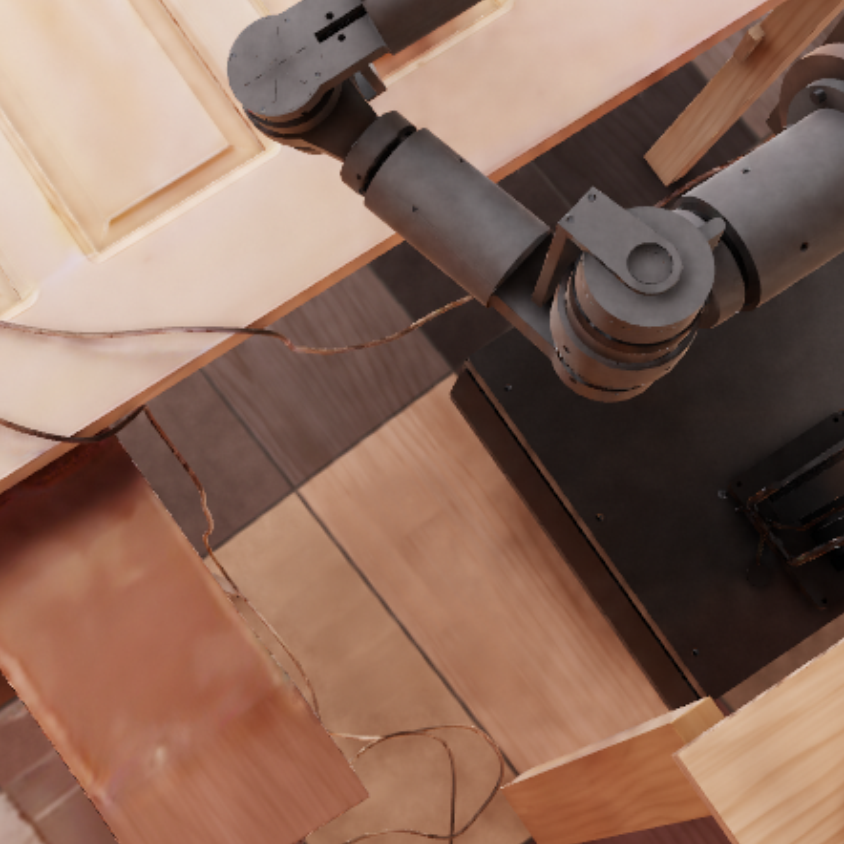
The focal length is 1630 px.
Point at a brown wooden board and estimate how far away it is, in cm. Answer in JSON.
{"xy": [146, 634], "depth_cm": 151.1}
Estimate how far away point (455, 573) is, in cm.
241.6
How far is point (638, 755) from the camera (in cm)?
178.0
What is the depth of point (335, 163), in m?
1.557
